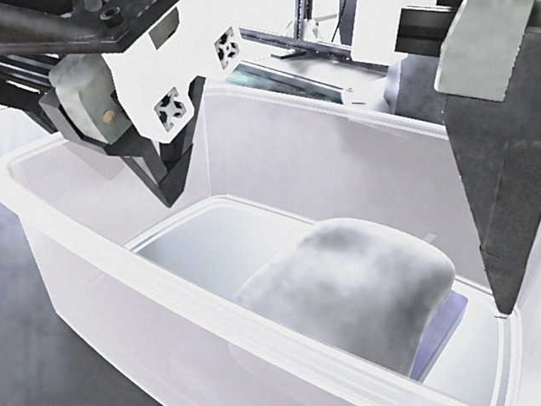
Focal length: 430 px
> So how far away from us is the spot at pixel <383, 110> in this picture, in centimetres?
approximately 38.6cm
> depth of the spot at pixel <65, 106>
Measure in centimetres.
approximately 13.2cm
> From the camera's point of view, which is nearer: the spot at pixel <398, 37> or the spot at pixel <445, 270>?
the spot at pixel <398, 37>
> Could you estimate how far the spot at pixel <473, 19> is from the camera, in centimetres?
approximately 8.8cm
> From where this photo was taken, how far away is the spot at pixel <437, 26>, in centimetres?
approximately 10.1cm
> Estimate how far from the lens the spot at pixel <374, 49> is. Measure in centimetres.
approximately 10.8cm
